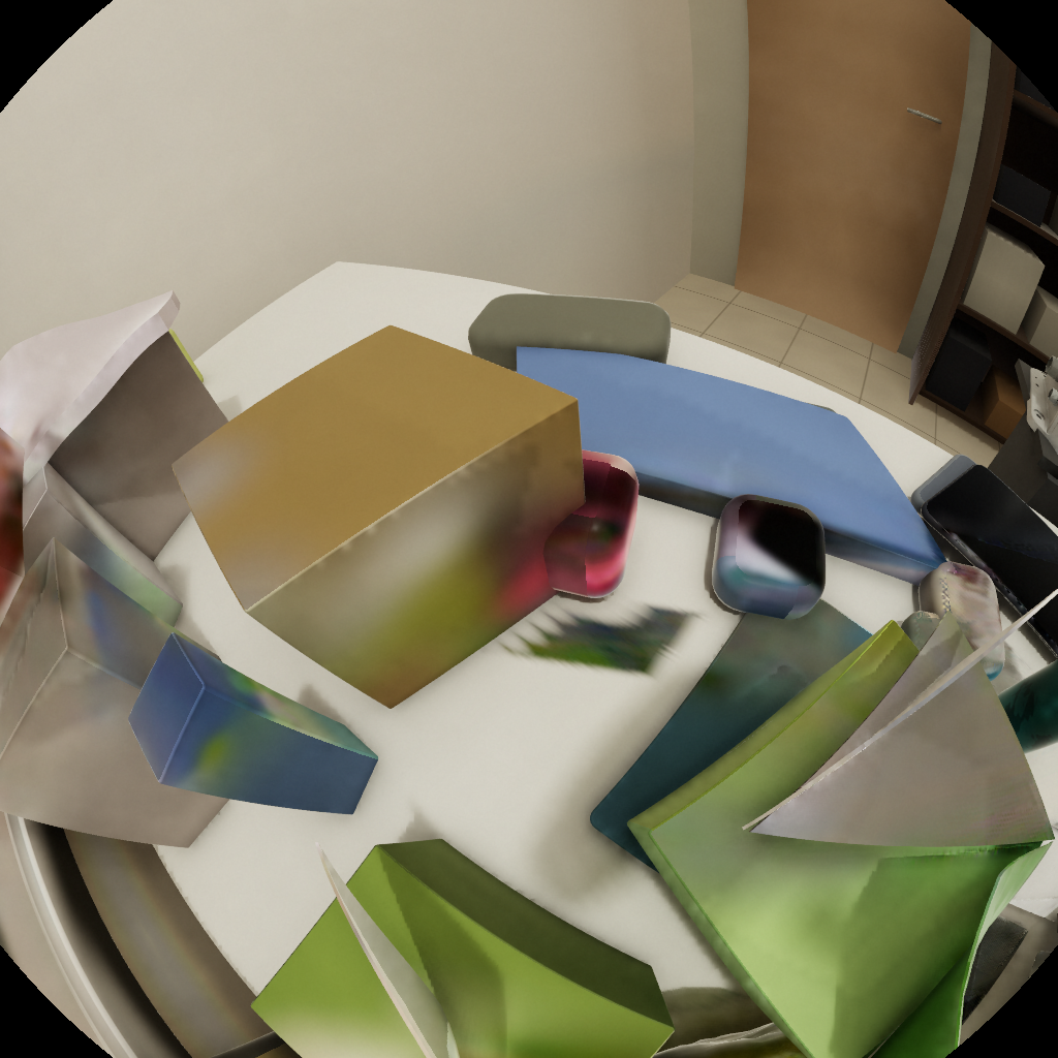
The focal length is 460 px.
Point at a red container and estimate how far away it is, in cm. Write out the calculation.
Location: (610, 480)
Edges: (575, 594), (610, 454)
Apparent span = sqrt((610 - 575)^2 + (594 - 454)^2) = 144 px
True span ≈ 7.0 cm
Distance from the camera = focal length * true span / apparent span = 460 * 7.0 / 144 = 22.4 cm
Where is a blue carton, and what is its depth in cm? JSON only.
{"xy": [228, 714], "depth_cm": 11.2}
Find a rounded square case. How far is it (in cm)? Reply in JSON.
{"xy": [756, 572], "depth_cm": 20.4}
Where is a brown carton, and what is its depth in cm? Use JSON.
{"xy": [430, 518], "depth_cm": 14.8}
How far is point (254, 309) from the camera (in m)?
0.62
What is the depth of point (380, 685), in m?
0.20
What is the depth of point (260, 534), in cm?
13.9
